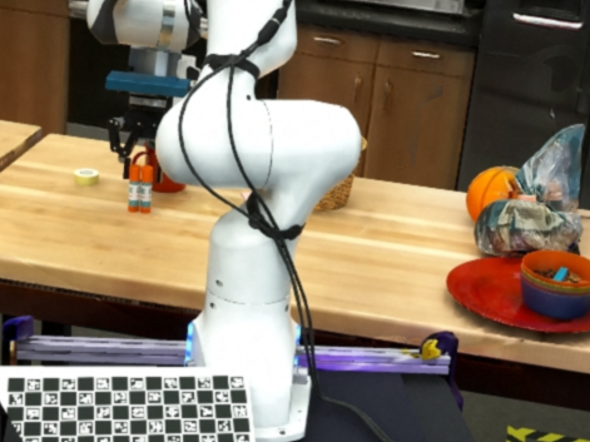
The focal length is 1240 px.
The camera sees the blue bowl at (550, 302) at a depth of 6 ft.
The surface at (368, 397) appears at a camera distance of 5 ft.
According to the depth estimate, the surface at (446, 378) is 6 ft from the camera.
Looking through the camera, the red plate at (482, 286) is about 6 ft away.
